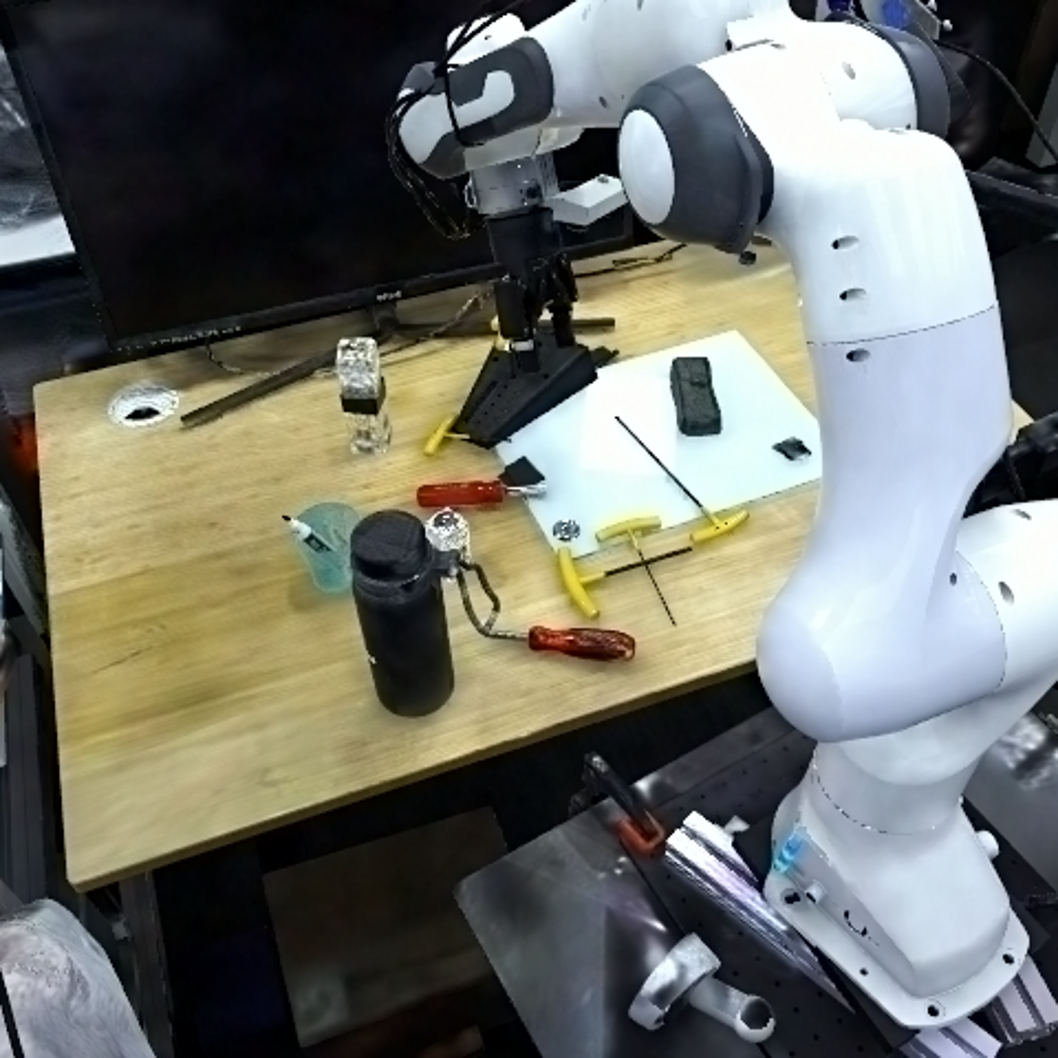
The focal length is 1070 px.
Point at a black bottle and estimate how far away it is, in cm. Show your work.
Position in the image: (419, 686)
Edges: (363, 639), (499, 609)
Size in the image = √((499 − 363)² + (639 − 609)²) = 139 px
Real size ≈ 13.1 cm
Depth = focal length × real size ÷ size in the image = 1070 × 13.1 ÷ 139 = 100.8 cm
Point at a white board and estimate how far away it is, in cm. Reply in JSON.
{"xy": [759, 408], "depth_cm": 139.8}
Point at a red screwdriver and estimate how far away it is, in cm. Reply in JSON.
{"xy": [609, 653], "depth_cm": 111.5}
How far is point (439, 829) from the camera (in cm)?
161.8
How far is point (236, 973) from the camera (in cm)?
151.9
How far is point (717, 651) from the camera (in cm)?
114.5
